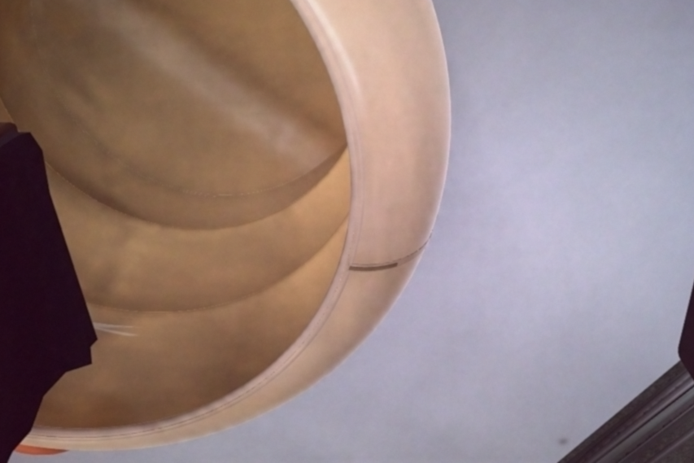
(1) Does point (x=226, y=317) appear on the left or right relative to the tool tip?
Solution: left
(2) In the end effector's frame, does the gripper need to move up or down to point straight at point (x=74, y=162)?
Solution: down
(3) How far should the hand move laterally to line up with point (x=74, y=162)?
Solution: left: 8.0 cm
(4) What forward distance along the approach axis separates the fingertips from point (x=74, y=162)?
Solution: 9.9 cm
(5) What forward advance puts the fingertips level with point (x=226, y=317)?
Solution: 4.2 cm
